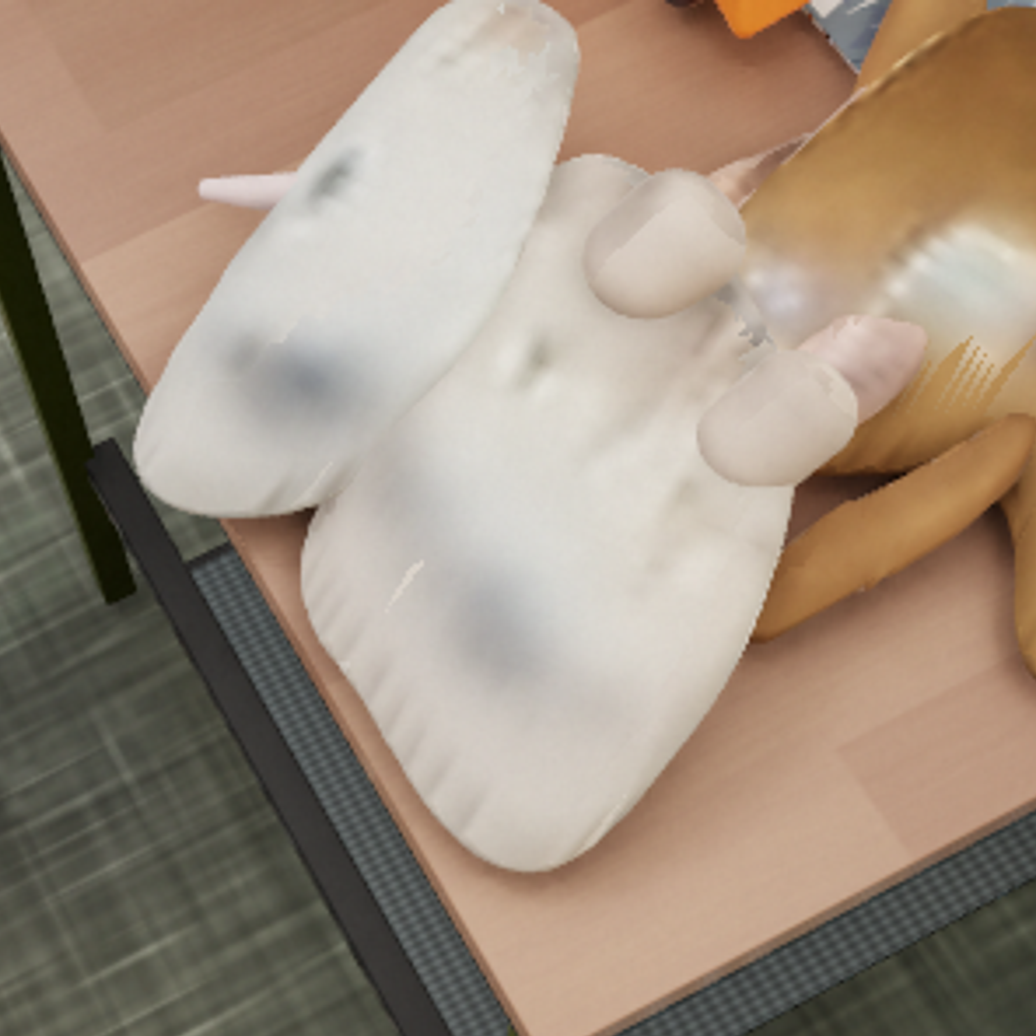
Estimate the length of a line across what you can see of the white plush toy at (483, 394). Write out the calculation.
Real span: about 20.2 cm
Edges: (291, 175), (728, 675)
Apparent span = sqrt((728 - 291)^2 + (675 - 175)^2) = 664 px
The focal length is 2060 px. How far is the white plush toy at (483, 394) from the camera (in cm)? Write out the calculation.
Depth = focal length * real span / apparent span = 2060 * 20.2 / 664 = 62.7 cm
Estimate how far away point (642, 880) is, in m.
0.580
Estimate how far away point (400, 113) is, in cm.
62.3
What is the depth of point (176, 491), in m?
0.623
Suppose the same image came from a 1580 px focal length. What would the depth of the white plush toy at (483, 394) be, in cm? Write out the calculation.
Depth = focal length * real span / apparent span = 1580 * 20.2 / 664 = 48.1 cm
